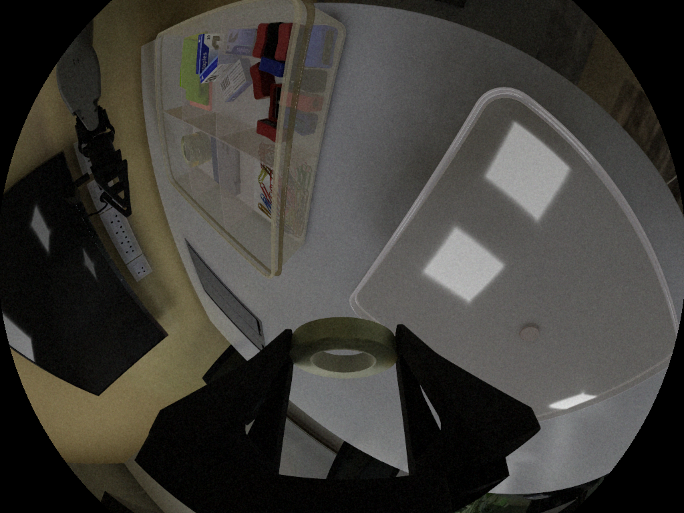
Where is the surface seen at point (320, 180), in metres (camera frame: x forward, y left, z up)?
(0.207, 0.019, 0.069)

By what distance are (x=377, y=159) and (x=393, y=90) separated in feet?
0.174

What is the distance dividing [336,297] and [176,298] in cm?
111.5

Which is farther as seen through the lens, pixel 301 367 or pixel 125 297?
pixel 125 297

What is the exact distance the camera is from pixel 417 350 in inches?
3.07

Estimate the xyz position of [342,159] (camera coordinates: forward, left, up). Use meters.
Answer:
(0.182, 0.000, 0.079)

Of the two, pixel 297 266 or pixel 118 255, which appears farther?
pixel 118 255

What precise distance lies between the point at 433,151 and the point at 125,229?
93.6cm

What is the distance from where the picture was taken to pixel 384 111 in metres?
0.140

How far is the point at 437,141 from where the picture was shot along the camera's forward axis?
0.131 m

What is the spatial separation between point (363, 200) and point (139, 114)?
752 mm

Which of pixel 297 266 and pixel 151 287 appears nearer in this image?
pixel 297 266

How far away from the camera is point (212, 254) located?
535 millimetres

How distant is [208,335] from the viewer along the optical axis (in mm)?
1444

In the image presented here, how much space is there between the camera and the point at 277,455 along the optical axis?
0.240 ft

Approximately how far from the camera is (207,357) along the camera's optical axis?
157.7cm

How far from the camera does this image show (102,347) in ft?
1.830
